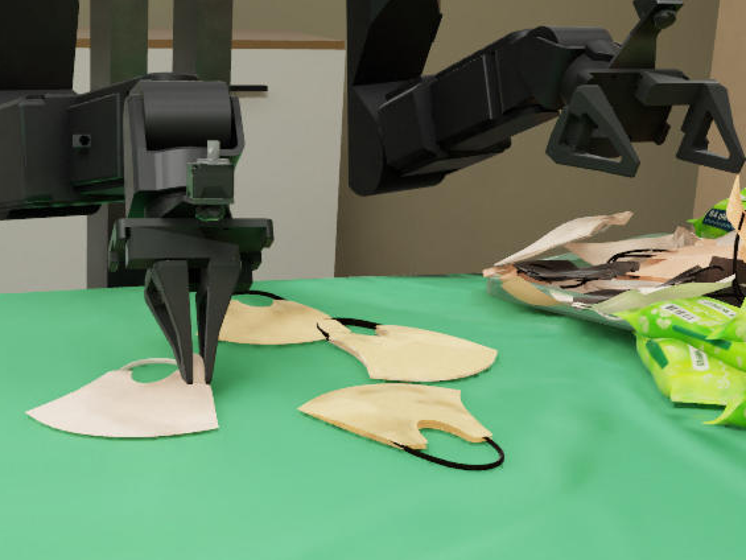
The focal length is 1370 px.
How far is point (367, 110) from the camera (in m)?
1.43
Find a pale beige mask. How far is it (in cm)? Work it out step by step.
Pixel: (91, 414)
Opposite edges: (27, 413), (211, 390)
Size in pixels = √((211 - 27)² + (413 - 390)²) = 185 px
True size ≈ 11.6 cm
Distance = focal length × true size / size in pixels = 1370 × 11.6 / 185 = 85.9 cm
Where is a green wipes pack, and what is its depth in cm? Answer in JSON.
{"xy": [701, 377], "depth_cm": 90.2}
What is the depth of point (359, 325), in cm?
105.5
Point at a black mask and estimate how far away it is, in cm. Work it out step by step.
Pixel: (567, 268)
Opposite edges: (526, 274), (634, 274)
Size in pixels = 634 - 526 = 108 px
True size ≈ 8.7 cm
Distance = focal length × true size / size in pixels = 1370 × 8.7 / 108 = 110.4 cm
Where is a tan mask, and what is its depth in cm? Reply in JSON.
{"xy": [417, 403], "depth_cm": 85.7}
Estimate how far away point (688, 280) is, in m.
1.04
